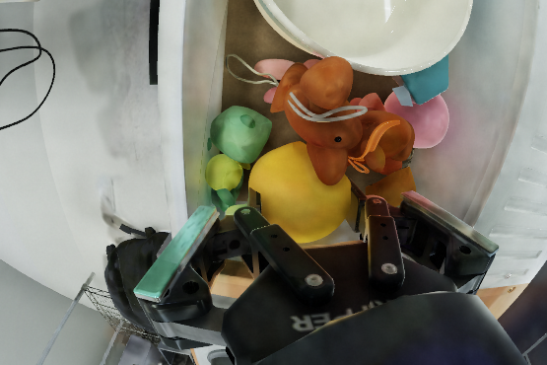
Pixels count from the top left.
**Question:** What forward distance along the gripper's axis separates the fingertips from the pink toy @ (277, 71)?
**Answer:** 0.3 inches

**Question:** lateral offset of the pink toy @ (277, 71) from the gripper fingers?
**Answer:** left by 0.6 inches

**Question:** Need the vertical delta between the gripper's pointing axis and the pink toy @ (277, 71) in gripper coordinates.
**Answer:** up by 2.9 inches

